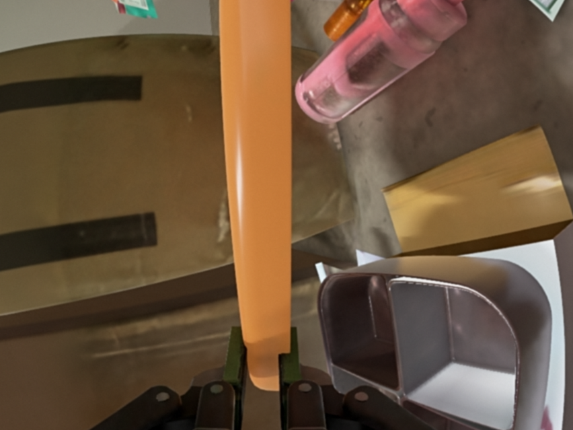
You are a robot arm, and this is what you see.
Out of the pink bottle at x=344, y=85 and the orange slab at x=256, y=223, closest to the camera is the orange slab.
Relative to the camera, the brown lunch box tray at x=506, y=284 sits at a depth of 162 millimeters.
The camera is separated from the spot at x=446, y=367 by 235 millimeters.
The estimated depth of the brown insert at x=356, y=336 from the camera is 323 millimeters.
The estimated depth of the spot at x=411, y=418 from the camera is 86 millimeters.
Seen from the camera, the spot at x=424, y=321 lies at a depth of 233 millimeters.
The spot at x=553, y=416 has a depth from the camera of 154 millimeters.
